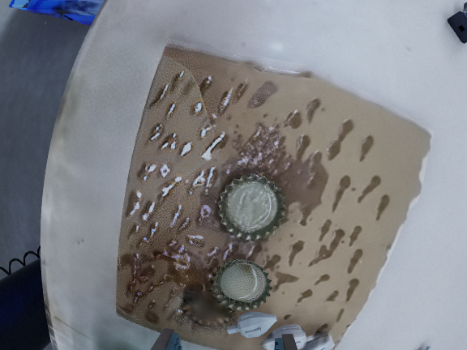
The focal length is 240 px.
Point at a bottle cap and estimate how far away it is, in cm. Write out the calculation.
Pixel: (259, 204)
Endpoints: (249, 176), (255, 241)
Size in the image = √((255 − 249)² + (241 − 176)²) = 65 px
Real size ≈ 3.0 cm
Distance from the camera = focal length × real size / size in the image = 240 × 3.0 / 65 = 11.1 cm
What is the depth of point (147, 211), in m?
0.12
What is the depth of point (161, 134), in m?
0.11
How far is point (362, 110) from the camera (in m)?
0.11
